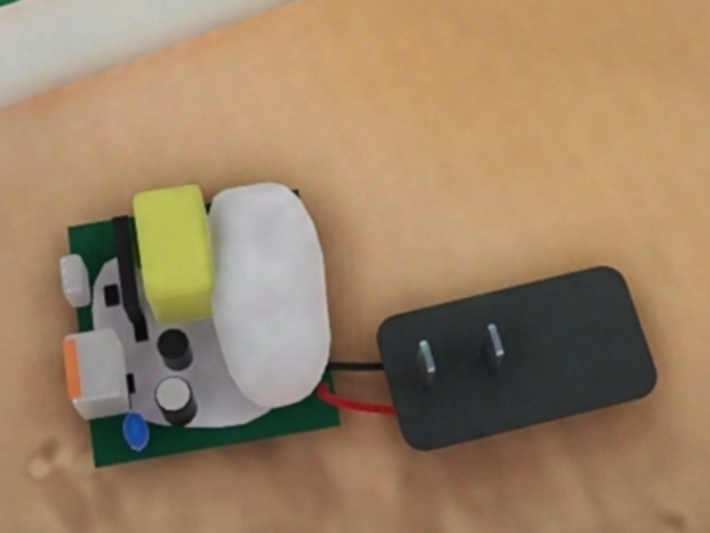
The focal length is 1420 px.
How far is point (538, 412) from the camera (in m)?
0.261
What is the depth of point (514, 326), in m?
0.267
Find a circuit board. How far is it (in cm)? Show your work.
Pixel: (151, 296)
Edges: (79, 329), (633, 302)
Apparent span = sqrt((633 - 79)^2 + (329 - 302)^2) = 555 px
True span: about 10.5 cm
Depth = focal length * true span / apparent span = 1420 * 10.5 / 555 = 26.9 cm
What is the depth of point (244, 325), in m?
0.252
